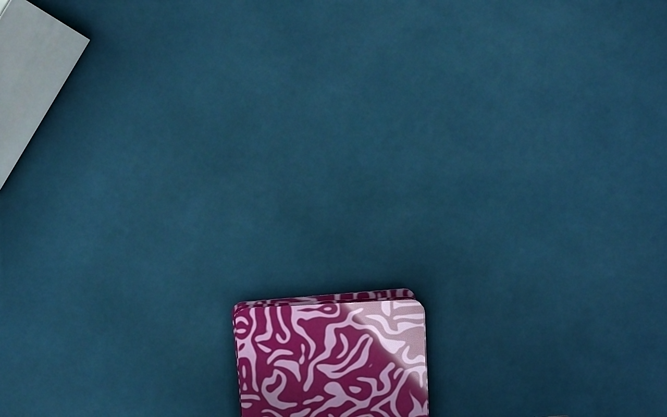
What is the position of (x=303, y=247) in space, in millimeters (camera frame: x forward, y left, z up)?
(213, 9, -12)

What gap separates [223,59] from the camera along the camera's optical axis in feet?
0.68

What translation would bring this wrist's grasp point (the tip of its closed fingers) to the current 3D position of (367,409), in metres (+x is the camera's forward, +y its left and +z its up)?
(0.063, -0.009, -0.008)

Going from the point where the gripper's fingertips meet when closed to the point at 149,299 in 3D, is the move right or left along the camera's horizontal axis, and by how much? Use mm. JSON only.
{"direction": "left", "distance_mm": 59}

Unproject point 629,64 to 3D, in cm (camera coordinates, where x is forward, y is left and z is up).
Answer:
(20.8, -9.0, 4.4)

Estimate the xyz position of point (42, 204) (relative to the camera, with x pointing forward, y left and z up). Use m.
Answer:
(0.211, 0.090, 0.001)

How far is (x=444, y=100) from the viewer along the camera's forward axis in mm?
209

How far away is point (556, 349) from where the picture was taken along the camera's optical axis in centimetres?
21.6

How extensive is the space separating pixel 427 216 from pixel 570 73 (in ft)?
0.20

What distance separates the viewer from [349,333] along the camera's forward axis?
0.681 feet

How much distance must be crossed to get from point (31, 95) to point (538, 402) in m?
0.18

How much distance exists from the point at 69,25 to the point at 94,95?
0.02 metres

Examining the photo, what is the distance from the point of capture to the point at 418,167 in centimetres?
21.1

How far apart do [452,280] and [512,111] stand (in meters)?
0.06

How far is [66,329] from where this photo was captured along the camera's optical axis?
215 millimetres

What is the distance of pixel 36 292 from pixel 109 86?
2.69 inches

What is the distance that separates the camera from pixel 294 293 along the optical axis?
0.21 meters

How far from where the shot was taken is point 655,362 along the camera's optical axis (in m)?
0.22

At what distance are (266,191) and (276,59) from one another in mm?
40

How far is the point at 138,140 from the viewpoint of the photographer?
21.0cm

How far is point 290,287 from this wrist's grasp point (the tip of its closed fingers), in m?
0.07
